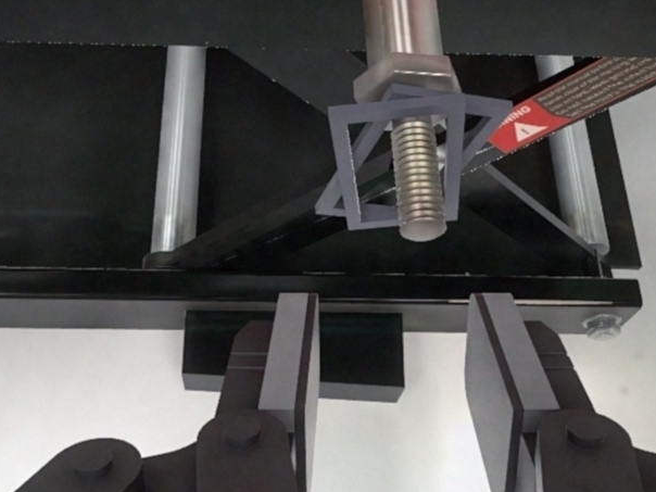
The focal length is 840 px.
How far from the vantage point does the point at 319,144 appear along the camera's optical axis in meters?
0.52

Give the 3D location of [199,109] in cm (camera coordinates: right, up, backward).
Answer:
(-7.7, 8.1, -50.1)

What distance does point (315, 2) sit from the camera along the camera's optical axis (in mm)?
245

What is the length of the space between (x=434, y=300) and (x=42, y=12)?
0.26 m

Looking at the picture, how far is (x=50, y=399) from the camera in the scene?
0.44m

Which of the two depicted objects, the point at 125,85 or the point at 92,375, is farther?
the point at 125,85

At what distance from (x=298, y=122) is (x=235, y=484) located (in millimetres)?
438

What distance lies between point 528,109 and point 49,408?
286 mm

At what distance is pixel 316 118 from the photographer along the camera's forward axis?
530 mm

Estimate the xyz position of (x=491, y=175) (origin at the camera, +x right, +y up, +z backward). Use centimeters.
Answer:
(7.7, 3.3, -39.6)

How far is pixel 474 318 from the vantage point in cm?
14.8

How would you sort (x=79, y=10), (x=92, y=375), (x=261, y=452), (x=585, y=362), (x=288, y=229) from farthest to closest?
(x=585, y=362)
(x=92, y=375)
(x=288, y=229)
(x=79, y=10)
(x=261, y=452)

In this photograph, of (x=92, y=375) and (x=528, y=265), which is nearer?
(x=92, y=375)

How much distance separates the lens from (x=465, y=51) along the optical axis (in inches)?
10.52

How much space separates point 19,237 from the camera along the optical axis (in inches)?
18.69

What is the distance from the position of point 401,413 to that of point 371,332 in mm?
50

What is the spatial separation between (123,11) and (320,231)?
0.19 metres

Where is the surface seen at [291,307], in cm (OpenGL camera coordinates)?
(-0.6, -1.1, -14.4)

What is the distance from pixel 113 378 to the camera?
45.0 cm

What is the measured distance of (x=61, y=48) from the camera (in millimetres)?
537

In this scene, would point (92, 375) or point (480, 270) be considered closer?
point (92, 375)

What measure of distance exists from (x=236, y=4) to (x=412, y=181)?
13.7 cm

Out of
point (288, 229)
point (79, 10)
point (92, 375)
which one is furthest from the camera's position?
point (92, 375)
